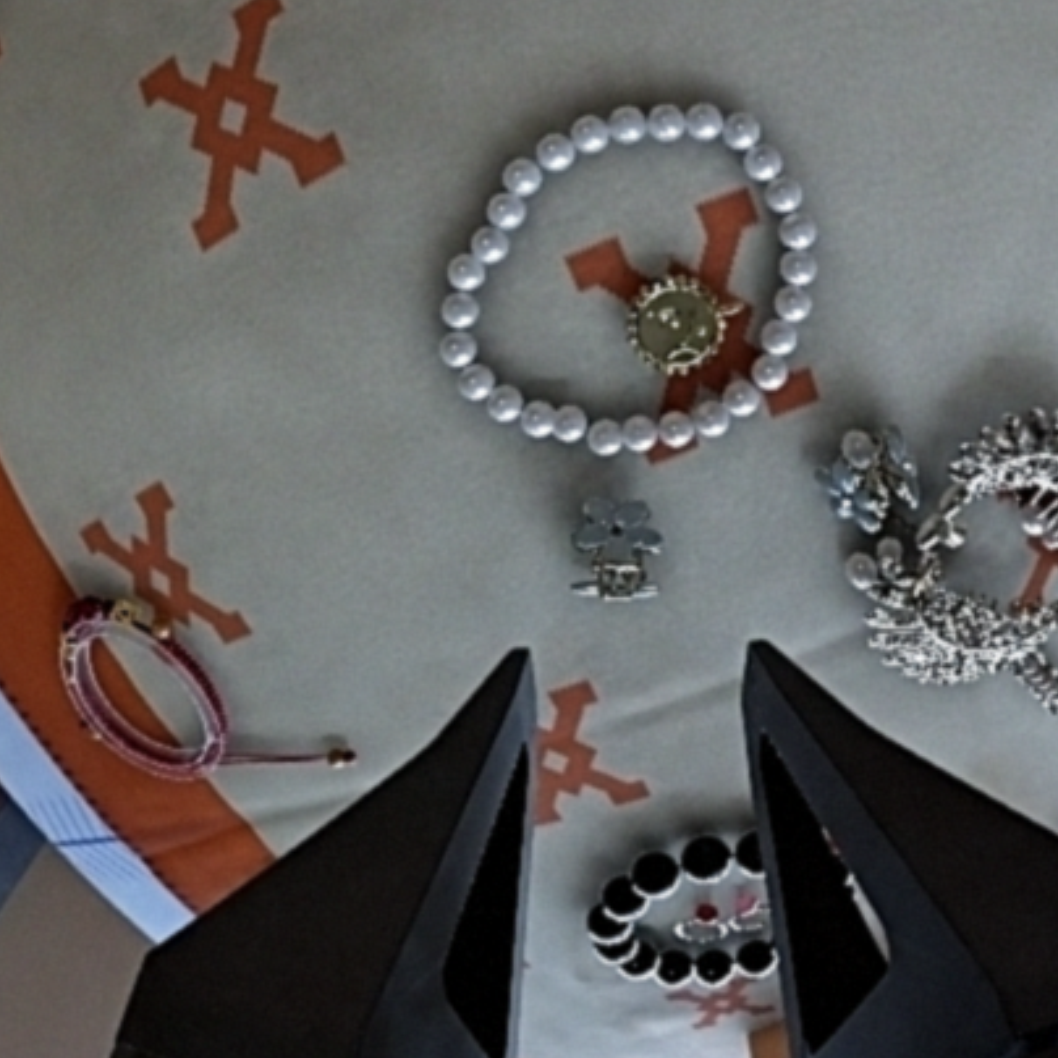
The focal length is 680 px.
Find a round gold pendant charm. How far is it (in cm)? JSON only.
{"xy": [684, 312], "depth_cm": 13.0}
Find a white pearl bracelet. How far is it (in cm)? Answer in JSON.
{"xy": [802, 234], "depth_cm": 12.1}
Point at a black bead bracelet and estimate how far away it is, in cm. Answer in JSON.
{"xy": [645, 878], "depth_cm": 17.9}
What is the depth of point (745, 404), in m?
0.134
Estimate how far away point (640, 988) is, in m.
0.230
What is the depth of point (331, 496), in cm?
14.8
